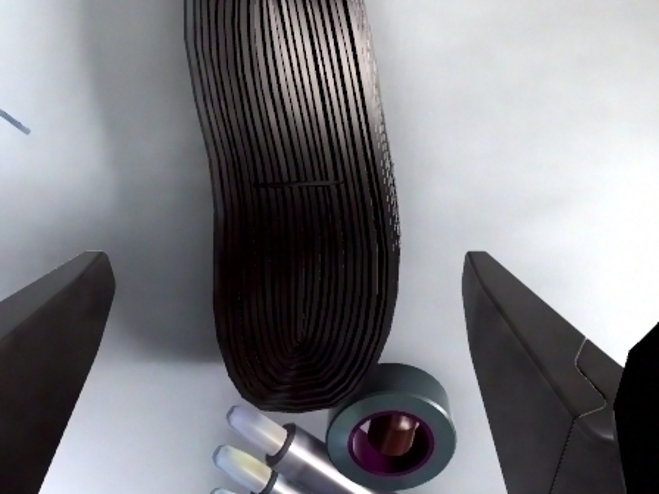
In terms of distance to the camera, between the spot at <412, 371> and the spot at <369, 362> the larger belongs to the spot at <412, 371>.
From the viewpoint of this photo, the spot at <255, 291> is 15.3 cm away.
Between the spot at <84, 153> and the spot at <294, 21>, the one that comes first in depth is the spot at <294, 21>.
Relative to the camera, the spot at <627, 135> sits at a depth of 16.1 cm.
